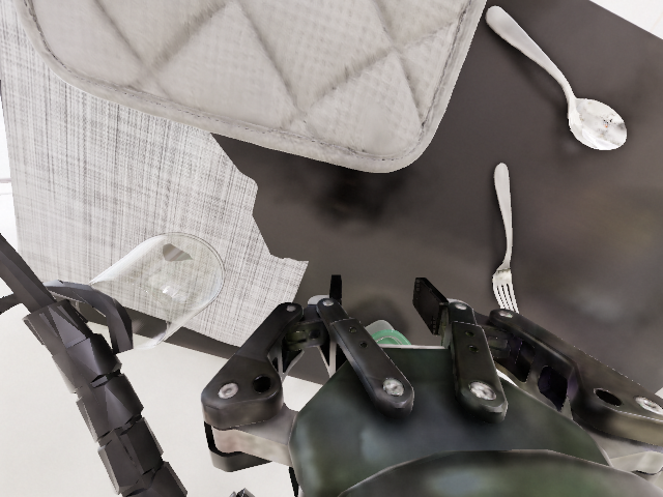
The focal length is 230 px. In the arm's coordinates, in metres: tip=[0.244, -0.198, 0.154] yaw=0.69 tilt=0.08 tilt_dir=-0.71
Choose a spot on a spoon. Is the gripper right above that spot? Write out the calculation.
Spoon: at (610, 135)
Going straight down, the gripper lands at: (360, 239)
Offset right in the picture ≈ 0.228 m
Offset up in the picture ≈ 0.113 m
Picture right, in the arm's axes = (cos(yaw), sin(yaw)) = (cos(0.69), sin(0.69)) = (0.771, 0.637)
Picture up, in the arm's axes = (-sin(yaw), cos(yaw)) = (-0.637, 0.771)
Move = offset right * picture right + offset up * picture up = 0.228 * (0.771, 0.637) + 0.113 * (-0.637, 0.771) = (0.104, 0.232) m
Goal = tip + move = (0.244, -0.198) + (0.104, 0.232) = (0.348, 0.034) m
Length of the move = sqrt(0.104^2 + 0.232^2) = 0.254 m
Lined up (within 0.02 m)? 0.254 >= 0.02, so no
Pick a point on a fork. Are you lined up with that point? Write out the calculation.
Fork: at (502, 188)
Going straight down, the gripper lands at: (360, 239)
Offset right in the picture ≈ 0.144 m
Offset up in the picture ≈ 0.061 m
Picture right, in the arm's axes = (cos(yaw), sin(yaw)) = (cos(0.69), sin(0.69)) = (0.771, 0.637)
Picture up, in the arm's axes = (-sin(yaw), cos(yaw)) = (-0.637, 0.771)
Move = offset right * picture right + offset up * picture up = 0.144 * (0.771, 0.637) + 0.061 * (-0.637, 0.771) = (0.072, 0.139) m
Goal = tip + move = (0.244, -0.198) + (0.072, 0.139) = (0.316, -0.059) m
Length of the move = sqrt(0.072^2 + 0.139^2) = 0.157 m
Lined up (within 0.02 m)? 0.157 >= 0.02, so no
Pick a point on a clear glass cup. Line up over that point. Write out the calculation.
Clear glass cup: at (162, 270)
Going straight down, the gripper lands at: (360, 239)
Offset right in the picture ≈ -0.172 m
Offset up in the picture ≈ -0.001 m
Picture right, in the arm's axes = (cos(yaw), sin(yaw)) = (cos(0.69), sin(0.69)) = (0.771, 0.637)
Picture up, in the arm's axes = (-sin(yaw), cos(yaw)) = (-0.637, 0.771)
Move = offset right * picture right + offset up * picture up = -0.172 * (0.771, 0.637) + (-0.001) * (-0.637, 0.771) = (-0.132, -0.110) m
Goal = tip + move = (0.244, -0.198) + (-0.132, -0.110) = (0.112, -0.308) m
Length of the move = sqrt((-0.132)^2 + (-0.110)^2) = 0.172 m
Lined up before the move (within 0.02 m)? 0.172 >= 0.02, so no
